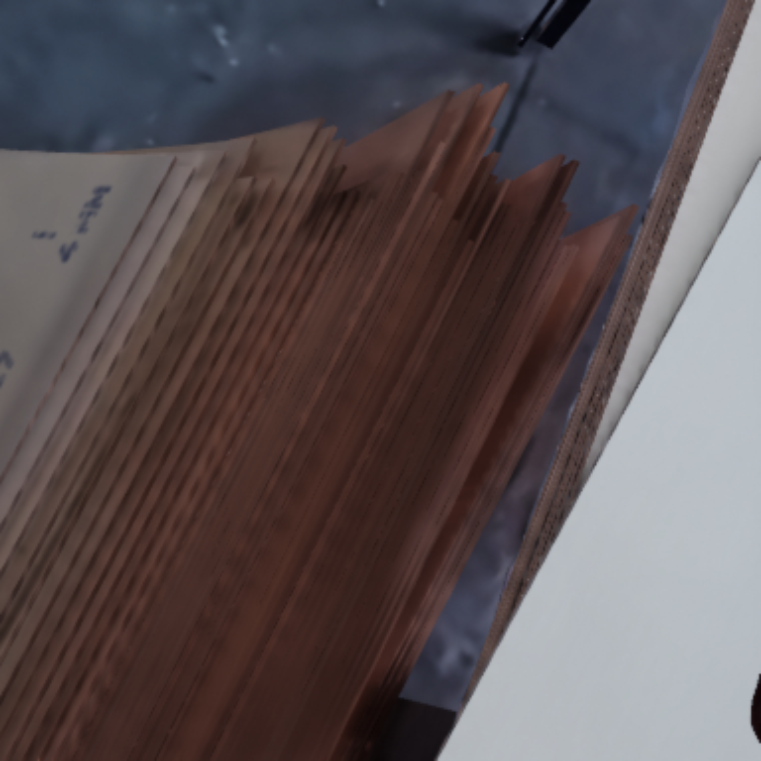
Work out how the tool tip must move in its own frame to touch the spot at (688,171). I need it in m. 0.140 right, 0.044 down, 0.293 forward
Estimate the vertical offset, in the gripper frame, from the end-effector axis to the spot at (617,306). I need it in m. 0.092 down
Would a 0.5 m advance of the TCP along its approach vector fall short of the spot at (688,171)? No.
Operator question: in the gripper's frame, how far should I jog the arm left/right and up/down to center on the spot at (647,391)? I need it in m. 0.117 right, 0.098 down
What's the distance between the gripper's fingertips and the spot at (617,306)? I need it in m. 0.323
